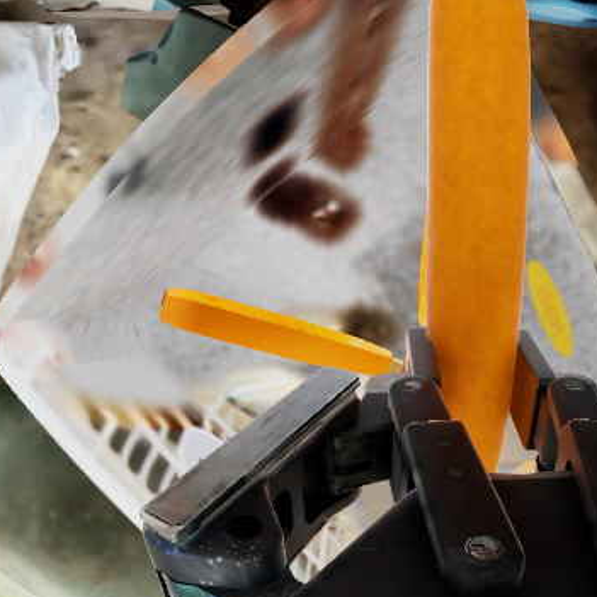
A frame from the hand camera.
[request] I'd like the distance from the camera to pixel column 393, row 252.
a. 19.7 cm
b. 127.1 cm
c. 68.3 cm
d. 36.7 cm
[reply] d
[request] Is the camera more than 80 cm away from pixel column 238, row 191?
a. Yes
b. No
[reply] b
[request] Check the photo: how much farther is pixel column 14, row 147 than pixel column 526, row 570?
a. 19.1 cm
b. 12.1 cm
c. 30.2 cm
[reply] c
